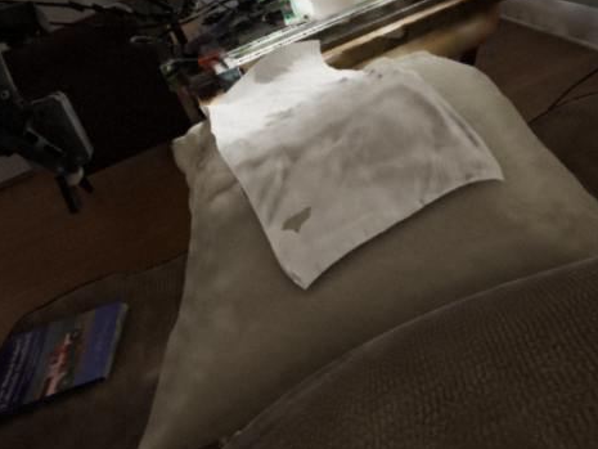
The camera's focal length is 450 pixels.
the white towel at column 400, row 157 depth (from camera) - 14 inches
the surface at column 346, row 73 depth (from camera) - 21 inches
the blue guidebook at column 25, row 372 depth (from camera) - 31 inches
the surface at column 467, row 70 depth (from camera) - 20 inches
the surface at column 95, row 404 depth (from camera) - 27 inches
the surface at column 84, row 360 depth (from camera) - 30 inches
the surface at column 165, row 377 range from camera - 14 inches
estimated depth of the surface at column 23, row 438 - 27 inches
